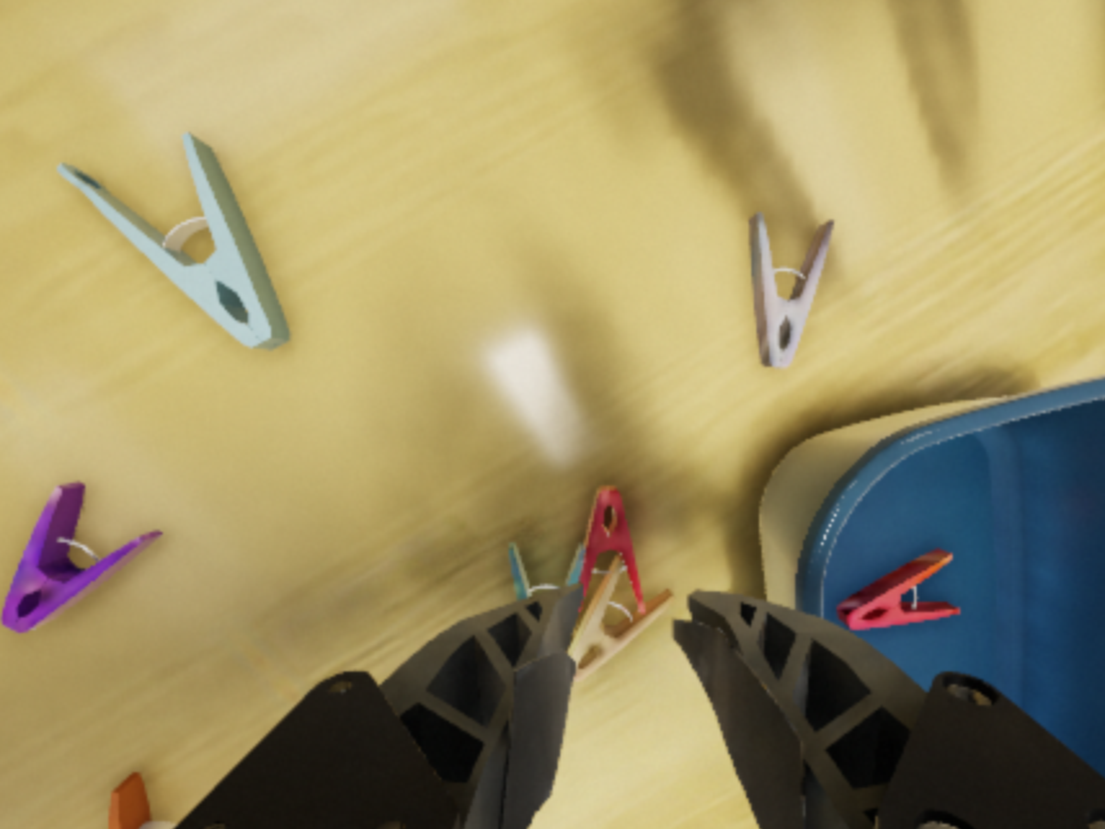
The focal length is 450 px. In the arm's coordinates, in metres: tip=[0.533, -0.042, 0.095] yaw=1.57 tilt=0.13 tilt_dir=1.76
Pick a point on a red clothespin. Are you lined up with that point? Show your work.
Red clothespin: at (868, 610)
Going straight down, the gripper lands at: (608, 539)
Gap right in the picture ≈ 0.116 m
Gap up in the picture ≈ -0.038 m
Picture right, in the arm's axes = (cos(yaw), sin(yaw)) = (cos(1.57), sin(1.57)) = (0.001, 1.000)
Picture up, in the arm's axes = (-sin(yaw), cos(yaw)) = (-1.000, 0.001)
Move = gap right · picture right + gap up · picture up = 0.116 · (0.001, 1.000) + (-0.038) · (-1.000, 0.001) = (0.038, 0.116) m
New position = tip + move = (0.533, -0.042) + (0.038, 0.116) = (0.571, 0.074) m
Distance to move = √(0.038² + 0.116²) = 0.122 m
Lined up (within 0.02 m)? 0.122 ≥ 0.02, so no
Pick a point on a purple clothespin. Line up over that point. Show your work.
Purple clothespin: at (40, 574)
Going straight down, the gripper lands at: (608, 539)
Gap right in the picture ≈ -0.195 m
Gap up in the picture ≈ -0.003 m
Picture right, in the arm's axes = (cos(yaw), sin(yaw)) = (cos(1.57), sin(1.57)) = (0.001, 1.000)
Picture up, in the arm's axes = (-sin(yaw), cos(yaw)) = (-1.000, 0.001)
Move = gap right · picture right + gap up · picture up = -0.195 · (0.001, 1.000) + (-0.003) · (-1.000, 0.001) = (0.003, -0.195) m
New position = tip + move = (0.533, -0.042) + (0.003, -0.195) = (0.536, -0.237) m
Distance to move = √(0.003² + (-0.195)²) = 0.195 m
Lined up to begin with (within 0.02 m)? 0.195 ≥ 0.02, so no
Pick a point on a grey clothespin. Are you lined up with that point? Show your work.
Grey clothespin: at (768, 306)
Going straight down, the gripper lands at: (608, 539)
Gap right in the picture ≈ 0.061 m
Gap up in the picture ≈ 0.089 m
Picture right, in the arm's axes = (cos(yaw), sin(yaw)) = (cos(1.57), sin(1.57)) = (0.001, 1.000)
Picture up, in the arm's axes = (-sin(yaw), cos(yaw)) = (-1.000, 0.001)
Move = gap right · picture right + gap up · picture up = 0.061 · (0.001, 1.000) + 0.089 · (-1.000, 0.001) = (-0.089, 0.061) m
New position = tip + move = (0.533, -0.042) + (-0.089, 0.061) = (0.444, 0.019) m
Distance to move = √((-0.089)² + 0.061²) = 0.108 m
Lined up (within 0.02 m)? 0.108 ≥ 0.02, so no
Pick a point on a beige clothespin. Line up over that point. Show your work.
Beige clothespin: at (595, 652)
Going straight down, the gripper lands at: (608, 539)
Gap right in the picture ≈ -0.005 m
Gap up in the picture ≈ -0.052 m
Picture right, in the arm's axes = (cos(yaw), sin(yaw)) = (cos(1.57), sin(1.57)) = (0.001, 1.000)
Picture up, in the arm's axes = (-sin(yaw), cos(yaw)) = (-1.000, 0.001)
Move = gap right · picture right + gap up · picture up = -0.005 · (0.001, 1.000) + (-0.052) · (-1.000, 0.001) = (0.052, -0.005) m
New position = tip + move = (0.533, -0.042) + (0.052, -0.005) = (0.585, -0.047) m
Distance to move = √(0.052² + (-0.005)²) = 0.052 m
Lined up to begin with (within 0.02 m)? 0.052 ≥ 0.02, so no
